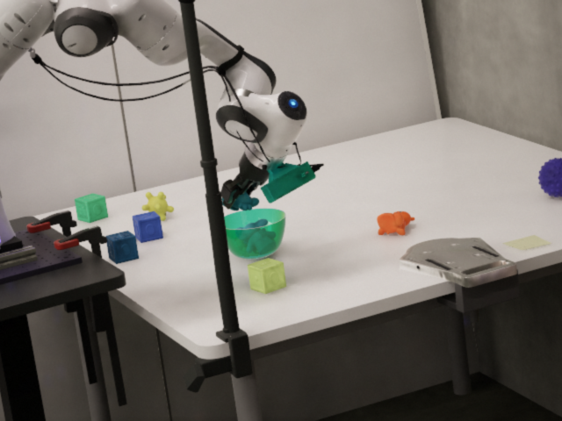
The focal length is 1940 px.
What is the distance between the grey metal plate at column 490, row 280 and the lime green cube at column 272, row 280, measured point to point? Report lengths in m. No need to be exact. Answer in a sentence. Answer: The straight-line distance between the grey metal plate at column 490, row 280 and the lime green cube at column 272, row 280 is 0.4 m.
What is the distance between the dark teal cube at column 124, row 245 and the yellow spiky toy at column 159, row 205, measured point to point? Report lengths in m. No need to be exact. Answer in a sentence. Answer: The straight-line distance between the dark teal cube at column 124, row 245 and the yellow spiky toy at column 159, row 205 is 0.3 m.
What is the distance between the blue cube at column 150, row 232 and pixel column 97, row 403, measured point to point? Report lengths in m. No need to be exact. Answer in a sentence. Answer: The straight-line distance between the blue cube at column 150, row 232 and pixel column 97, row 403 is 0.6 m.
What is the distance between pixel column 500, row 130 and pixel column 68, row 250, measured point to point? Report lengths in m. No need to be exact. Answer in a sentence. Answer: The straight-line distance between pixel column 500, row 130 and pixel column 68, row 250 is 1.4 m.
